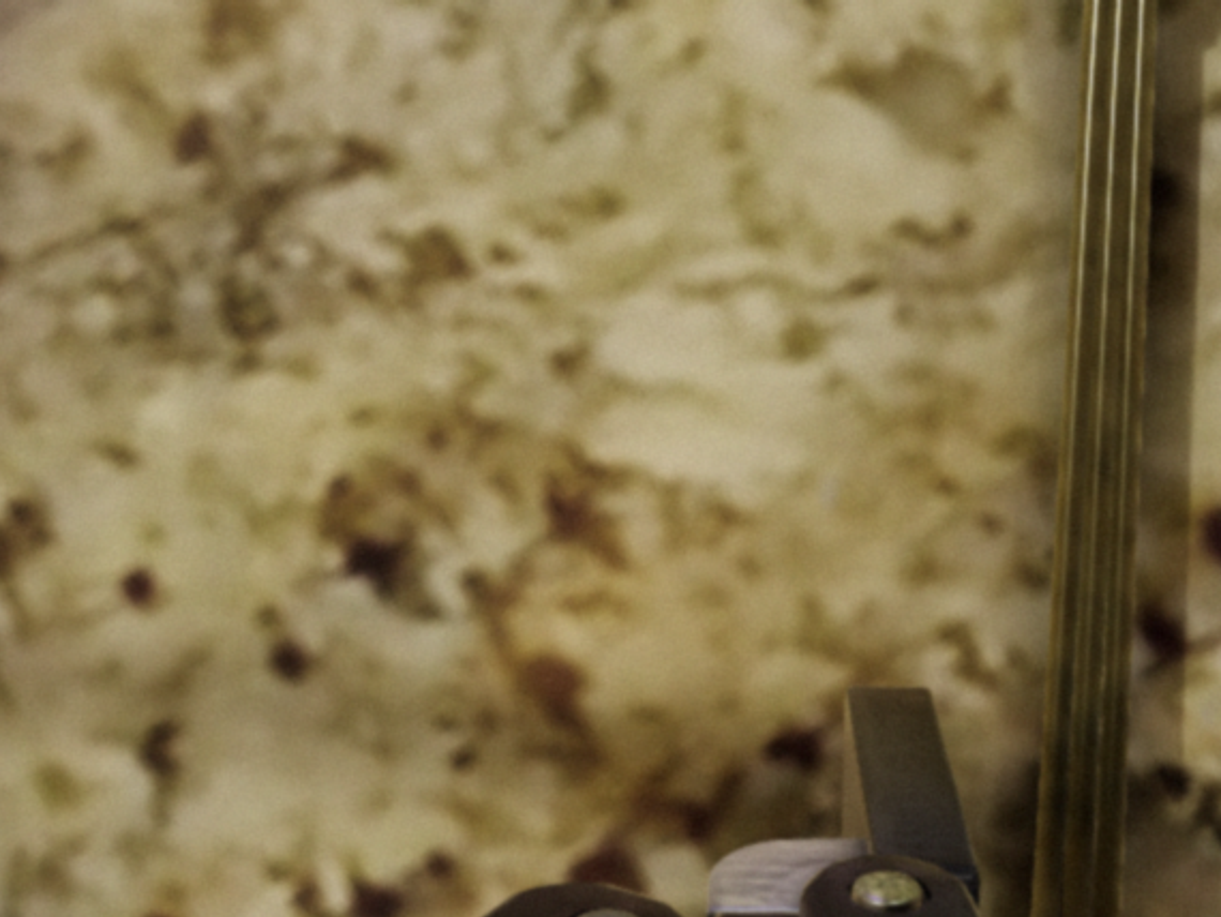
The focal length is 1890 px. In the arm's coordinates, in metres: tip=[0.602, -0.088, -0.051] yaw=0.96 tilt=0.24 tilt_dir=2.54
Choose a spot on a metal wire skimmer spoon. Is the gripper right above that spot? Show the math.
Metal wire skimmer spoon: at (1108, 337)
Going straight down, the gripper lands at: (1057, 764)
Gap right in the picture: about 0.003 m
Gap up in the picture: about 0.043 m
Picture right, in the arm's axes = (cos(yaw), sin(yaw)) = (cos(0.96), sin(0.96)) = (0.574, 0.819)
Picture up, in the arm's axes = (-sin(yaw), cos(yaw)) = (-0.819, 0.574)
Move = gap right * picture right + gap up * picture up = 0.003 * (0.574, 0.819) + 0.043 * (-0.819, 0.574) = (-0.033, 0.027) m
Target = tip + move = (0.602, -0.088) + (-0.033, 0.027) = (0.569, -0.061) m
Distance to move = sqrt((-0.033)^2 + 0.027^2) = 0.043 m
Lined up (within 0.02 m)? 0.043 >= 0.02, so no
